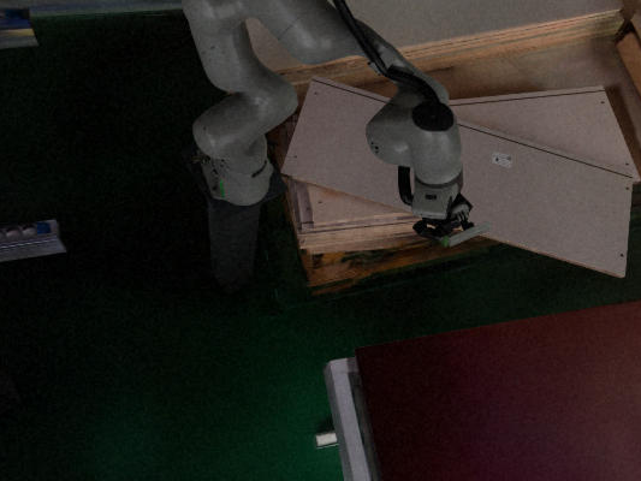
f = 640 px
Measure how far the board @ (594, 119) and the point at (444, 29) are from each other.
56 cm

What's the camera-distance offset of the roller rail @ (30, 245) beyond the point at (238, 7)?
55 cm

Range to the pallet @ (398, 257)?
239 cm

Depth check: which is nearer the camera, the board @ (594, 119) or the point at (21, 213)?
The board @ (594, 119)

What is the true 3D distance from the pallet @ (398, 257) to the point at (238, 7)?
143 cm

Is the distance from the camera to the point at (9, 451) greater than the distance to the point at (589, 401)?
Yes

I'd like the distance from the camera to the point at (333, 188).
180 cm

